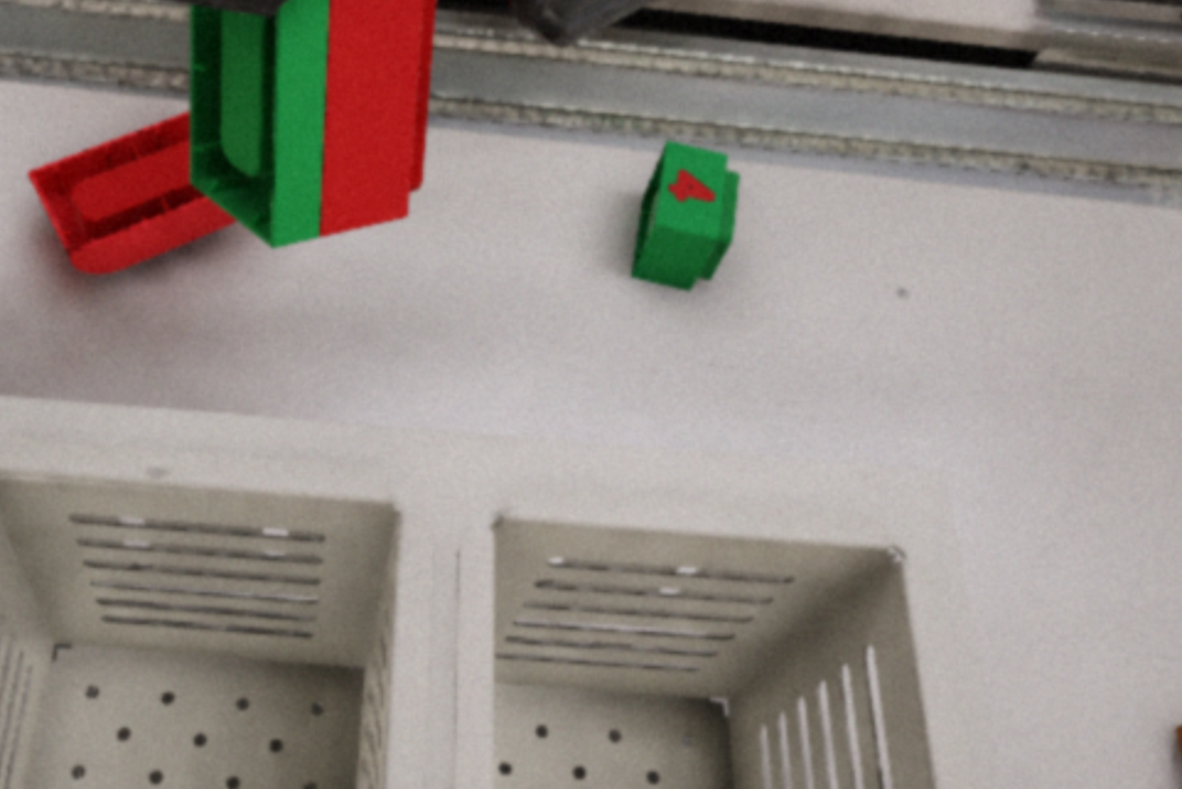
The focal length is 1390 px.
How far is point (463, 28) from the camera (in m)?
0.50
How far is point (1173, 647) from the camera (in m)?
0.39
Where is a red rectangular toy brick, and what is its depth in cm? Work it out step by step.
Position in the image: (133, 190)
Edges: (108, 141), (155, 255)
Size in the image = sqrt((155 - 108)^2 + (255 - 141)^2) = 123 px
True size: about 3.7 cm
Depth = focal length * true size / size in the image = 1390 * 3.7 / 123 = 41.8 cm
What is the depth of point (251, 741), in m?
0.33
